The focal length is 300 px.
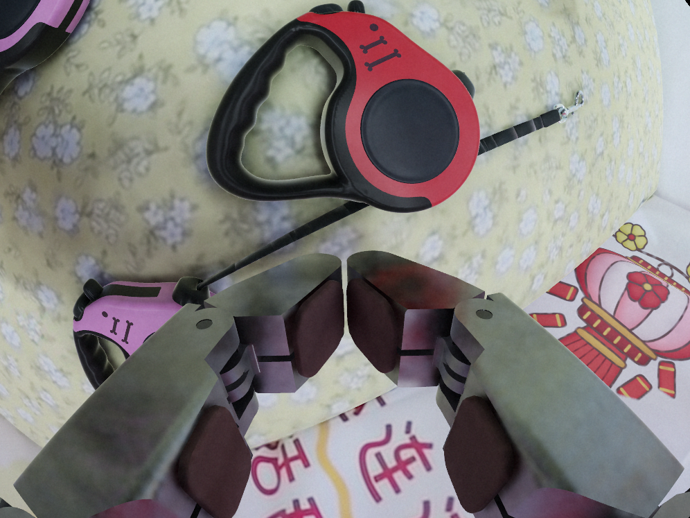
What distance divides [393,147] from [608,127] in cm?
28.4

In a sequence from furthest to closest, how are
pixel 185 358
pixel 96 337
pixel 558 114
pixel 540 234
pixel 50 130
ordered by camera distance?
pixel 540 234, pixel 558 114, pixel 96 337, pixel 50 130, pixel 185 358

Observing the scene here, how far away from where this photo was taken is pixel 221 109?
0.104 metres

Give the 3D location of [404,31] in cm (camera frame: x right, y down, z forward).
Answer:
(3.2, -12.3, 12.6)

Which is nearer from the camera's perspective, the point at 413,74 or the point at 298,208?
the point at 413,74

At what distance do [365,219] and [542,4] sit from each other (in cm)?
22.3

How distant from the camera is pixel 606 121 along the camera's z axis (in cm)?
19.8

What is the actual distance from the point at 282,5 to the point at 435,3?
0.087 m

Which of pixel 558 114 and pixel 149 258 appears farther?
pixel 558 114

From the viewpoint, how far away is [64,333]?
13.8 centimetres

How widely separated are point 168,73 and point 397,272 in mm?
138

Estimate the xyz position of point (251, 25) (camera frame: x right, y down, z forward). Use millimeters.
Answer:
(-44, -111, 106)

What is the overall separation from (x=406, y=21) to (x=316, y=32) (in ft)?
0.206

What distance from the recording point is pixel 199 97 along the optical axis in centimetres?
11.5

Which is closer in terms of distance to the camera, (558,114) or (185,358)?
(185,358)

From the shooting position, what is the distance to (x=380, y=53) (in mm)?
104

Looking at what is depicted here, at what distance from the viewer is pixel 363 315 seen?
0.103 metres

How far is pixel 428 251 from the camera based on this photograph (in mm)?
196

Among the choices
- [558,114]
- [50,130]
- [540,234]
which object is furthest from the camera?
[540,234]

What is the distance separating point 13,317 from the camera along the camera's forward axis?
116 mm

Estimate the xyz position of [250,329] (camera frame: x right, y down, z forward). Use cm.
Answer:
(-2.8, 2.1, 8.3)

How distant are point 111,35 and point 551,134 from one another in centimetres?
29.6

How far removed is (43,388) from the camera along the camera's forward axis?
146 millimetres
